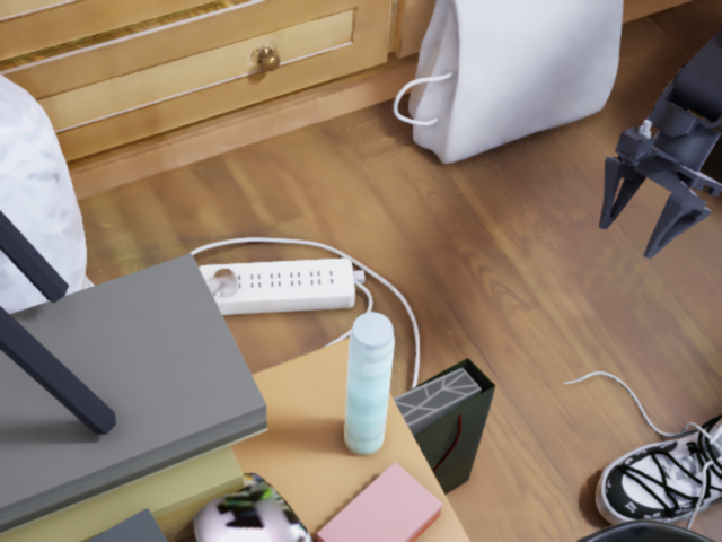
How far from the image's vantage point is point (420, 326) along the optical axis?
5.116 feet

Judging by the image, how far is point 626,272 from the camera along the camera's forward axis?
1630 millimetres

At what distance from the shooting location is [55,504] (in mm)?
783

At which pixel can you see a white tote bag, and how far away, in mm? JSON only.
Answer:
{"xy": [539, 51], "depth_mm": 1654}

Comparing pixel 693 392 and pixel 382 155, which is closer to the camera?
pixel 693 392

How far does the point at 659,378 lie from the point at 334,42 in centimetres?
64.9

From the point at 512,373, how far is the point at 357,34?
531 mm

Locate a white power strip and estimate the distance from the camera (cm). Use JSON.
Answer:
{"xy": [262, 291], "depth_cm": 154.6}

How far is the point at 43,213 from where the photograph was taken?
1208 mm

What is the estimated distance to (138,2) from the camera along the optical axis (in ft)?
4.673

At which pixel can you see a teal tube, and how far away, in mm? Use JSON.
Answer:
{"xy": [366, 355], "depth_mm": 798}

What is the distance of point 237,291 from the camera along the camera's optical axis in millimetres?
1545

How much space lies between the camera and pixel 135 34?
4.798 feet

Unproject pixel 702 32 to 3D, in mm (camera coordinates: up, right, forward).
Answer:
(406, 581, 1955)

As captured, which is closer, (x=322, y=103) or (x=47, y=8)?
(x=47, y=8)

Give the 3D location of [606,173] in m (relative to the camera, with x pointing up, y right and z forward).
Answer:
(0.104, 0.260, 1.220)

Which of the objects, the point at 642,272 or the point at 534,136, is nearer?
the point at 642,272

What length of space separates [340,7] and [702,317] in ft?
2.161

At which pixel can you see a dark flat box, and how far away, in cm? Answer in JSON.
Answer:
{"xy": [123, 404], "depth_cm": 80.7}

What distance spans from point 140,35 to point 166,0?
5.8 centimetres

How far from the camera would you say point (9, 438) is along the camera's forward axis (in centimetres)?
78.7
